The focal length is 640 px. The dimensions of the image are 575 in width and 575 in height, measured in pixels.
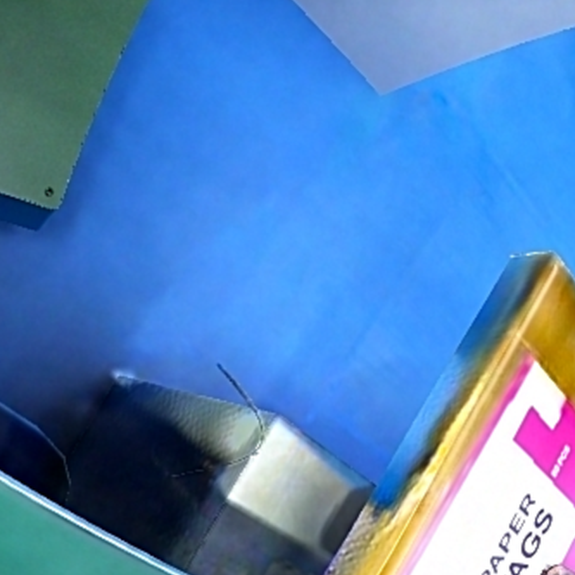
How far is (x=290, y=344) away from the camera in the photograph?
1257mm

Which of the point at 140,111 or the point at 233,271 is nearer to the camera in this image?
the point at 140,111

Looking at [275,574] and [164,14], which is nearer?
[275,574]

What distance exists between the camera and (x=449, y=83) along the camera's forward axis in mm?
1497

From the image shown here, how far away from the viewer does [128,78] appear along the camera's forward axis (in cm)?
111.4

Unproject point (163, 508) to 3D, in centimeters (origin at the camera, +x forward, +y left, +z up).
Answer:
(62.8, 13.5, -22.3)

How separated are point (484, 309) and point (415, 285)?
3.361 feet

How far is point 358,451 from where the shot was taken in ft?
4.344

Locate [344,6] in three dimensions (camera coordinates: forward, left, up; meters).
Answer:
(1.219, -0.091, 0.577)

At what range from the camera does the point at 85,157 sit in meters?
1.073

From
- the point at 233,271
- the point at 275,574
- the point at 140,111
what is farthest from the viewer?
the point at 233,271

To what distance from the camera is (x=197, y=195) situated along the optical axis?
117.4 cm

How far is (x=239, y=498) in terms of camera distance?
21.61 inches

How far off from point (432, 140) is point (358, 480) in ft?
3.420

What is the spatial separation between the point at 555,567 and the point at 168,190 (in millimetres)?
940

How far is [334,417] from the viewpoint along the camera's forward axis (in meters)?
1.298

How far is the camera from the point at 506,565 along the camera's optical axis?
14.37 inches

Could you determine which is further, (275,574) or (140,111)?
(140,111)

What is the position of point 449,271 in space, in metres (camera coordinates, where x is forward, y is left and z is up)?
(1.474, -0.380, 0.042)

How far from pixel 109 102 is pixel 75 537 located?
37.81 inches

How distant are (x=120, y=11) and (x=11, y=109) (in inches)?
8.20

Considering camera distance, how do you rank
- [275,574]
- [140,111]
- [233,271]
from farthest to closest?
1. [233,271]
2. [140,111]
3. [275,574]

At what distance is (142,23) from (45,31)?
1.182 ft
